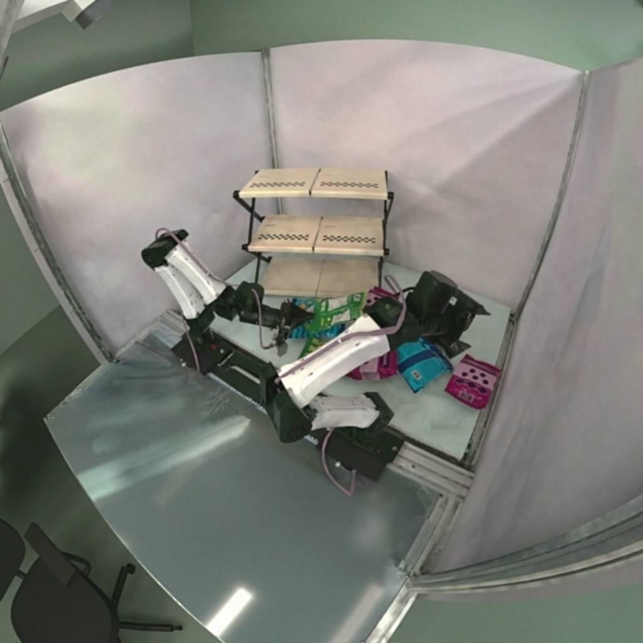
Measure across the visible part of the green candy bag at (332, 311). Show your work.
Real size ~ 16.4 cm
Opposite edges: (312, 318), (366, 300)
Size in pixels = sqrt((366 - 312)**2 + (318 - 300)**2) = 57 px
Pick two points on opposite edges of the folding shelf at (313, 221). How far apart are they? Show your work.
Real size ~ 47.7 cm
Opposite edges: (313, 168), (313, 296)
Size in pixels = 296 - 168 = 128 px
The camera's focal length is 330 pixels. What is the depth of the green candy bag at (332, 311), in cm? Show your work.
Distance from the camera = focal length * real size / size in pixels = 330 * 16.4 / 57 = 94.9 cm
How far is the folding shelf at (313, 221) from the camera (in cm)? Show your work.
Distance from the camera = focal length * real size / size in pixels = 330 * 47.7 / 128 = 123.0 cm
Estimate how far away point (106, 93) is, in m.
0.697
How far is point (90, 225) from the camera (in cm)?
85.2
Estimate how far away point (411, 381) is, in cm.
91.6
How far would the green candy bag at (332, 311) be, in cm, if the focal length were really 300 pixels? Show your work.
Distance from the camera = focal length * real size / size in pixels = 300 * 16.4 / 57 = 86.3 cm
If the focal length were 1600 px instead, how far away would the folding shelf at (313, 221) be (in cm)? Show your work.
Distance from the camera = focal length * real size / size in pixels = 1600 * 47.7 / 128 = 596.2 cm
